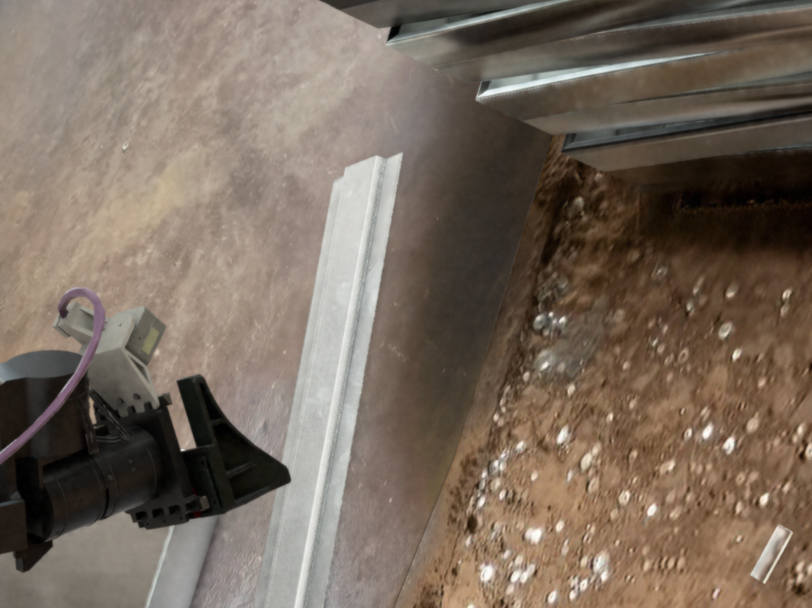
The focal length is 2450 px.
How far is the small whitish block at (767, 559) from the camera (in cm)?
147.8
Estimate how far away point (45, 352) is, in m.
1.707
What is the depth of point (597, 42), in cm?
149.8
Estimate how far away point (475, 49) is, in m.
1.562
